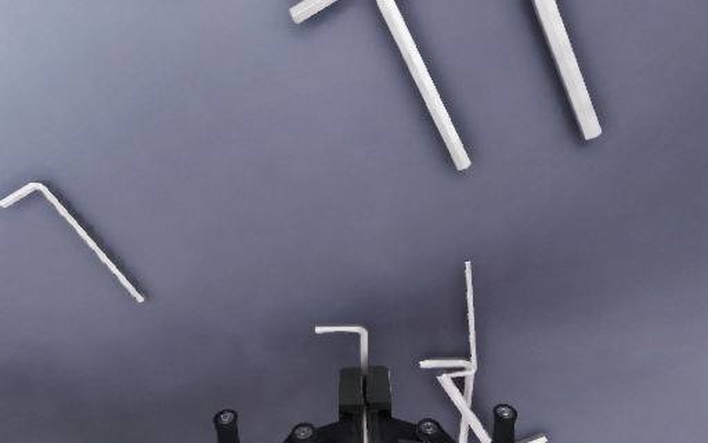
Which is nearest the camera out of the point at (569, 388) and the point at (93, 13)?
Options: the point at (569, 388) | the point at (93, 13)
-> the point at (93, 13)
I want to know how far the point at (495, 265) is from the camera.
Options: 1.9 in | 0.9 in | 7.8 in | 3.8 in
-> 7.8 in
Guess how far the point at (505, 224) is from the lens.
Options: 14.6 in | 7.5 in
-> 7.5 in
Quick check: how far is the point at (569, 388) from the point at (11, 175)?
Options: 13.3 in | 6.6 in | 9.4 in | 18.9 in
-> 9.4 in
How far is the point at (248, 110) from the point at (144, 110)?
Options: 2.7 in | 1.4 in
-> 1.4 in
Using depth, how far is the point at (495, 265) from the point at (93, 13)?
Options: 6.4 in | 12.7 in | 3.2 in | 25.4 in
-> 6.4 in
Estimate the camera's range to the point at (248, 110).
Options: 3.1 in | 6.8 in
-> 6.8 in
